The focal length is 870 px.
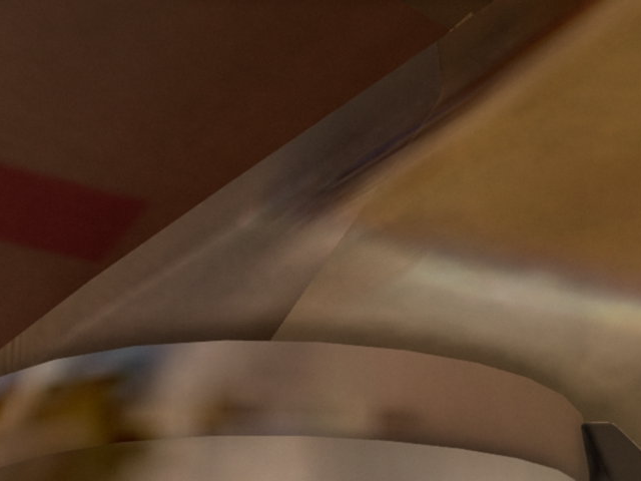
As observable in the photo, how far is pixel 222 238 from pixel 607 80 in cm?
3.8

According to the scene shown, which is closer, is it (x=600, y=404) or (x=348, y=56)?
(x=600, y=404)

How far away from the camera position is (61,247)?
24.4 cm

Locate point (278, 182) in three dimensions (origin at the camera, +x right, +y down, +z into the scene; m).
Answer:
(-0.004, -0.005, 0.080)

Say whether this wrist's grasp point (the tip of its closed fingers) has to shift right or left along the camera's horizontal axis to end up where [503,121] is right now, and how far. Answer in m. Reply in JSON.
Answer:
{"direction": "right", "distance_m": 0.022}

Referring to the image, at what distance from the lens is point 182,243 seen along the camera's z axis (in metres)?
0.089

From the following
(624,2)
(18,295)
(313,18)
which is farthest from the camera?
(18,295)

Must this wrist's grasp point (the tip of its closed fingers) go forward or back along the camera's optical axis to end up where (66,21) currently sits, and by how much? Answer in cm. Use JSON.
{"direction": "forward", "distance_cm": 6.7}

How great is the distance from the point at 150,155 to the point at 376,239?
0.450ft

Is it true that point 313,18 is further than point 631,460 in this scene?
Yes

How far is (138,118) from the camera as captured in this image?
7.92 inches

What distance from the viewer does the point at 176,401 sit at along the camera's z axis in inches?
3.49

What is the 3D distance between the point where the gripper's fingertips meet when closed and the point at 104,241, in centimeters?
14.5

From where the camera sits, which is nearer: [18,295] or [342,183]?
[342,183]

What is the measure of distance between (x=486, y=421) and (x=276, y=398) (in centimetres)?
2.3

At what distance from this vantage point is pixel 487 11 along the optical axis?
68mm

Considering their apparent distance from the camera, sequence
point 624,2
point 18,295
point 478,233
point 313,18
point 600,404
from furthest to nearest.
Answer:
point 18,295 → point 313,18 → point 600,404 → point 478,233 → point 624,2

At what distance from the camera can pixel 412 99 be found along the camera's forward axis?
7.1cm

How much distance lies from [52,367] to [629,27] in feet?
0.221

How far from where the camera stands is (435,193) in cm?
7.9

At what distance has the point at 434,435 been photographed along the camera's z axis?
0.297ft

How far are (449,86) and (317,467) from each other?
0.128 ft

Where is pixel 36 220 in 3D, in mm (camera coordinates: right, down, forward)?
(-76, -5, 233)

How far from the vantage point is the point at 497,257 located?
0.087 meters

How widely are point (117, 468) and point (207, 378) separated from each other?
12mm

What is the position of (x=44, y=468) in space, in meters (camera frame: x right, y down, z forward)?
(-0.028, 0.023, 0.088)

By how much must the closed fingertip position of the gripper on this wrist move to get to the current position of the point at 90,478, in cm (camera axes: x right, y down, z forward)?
(-1.6, -0.1, -2.4)
